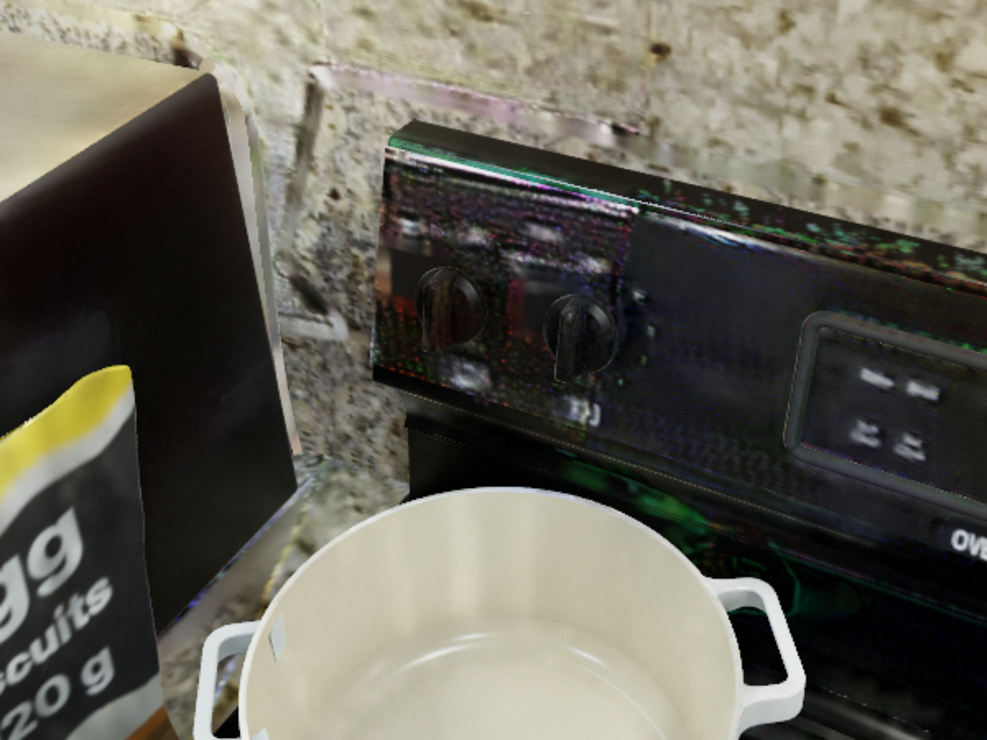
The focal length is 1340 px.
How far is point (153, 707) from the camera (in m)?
0.76
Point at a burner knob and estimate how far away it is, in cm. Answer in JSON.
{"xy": [569, 326], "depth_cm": 68.4}
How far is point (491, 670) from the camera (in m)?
0.78
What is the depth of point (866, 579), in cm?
74.0
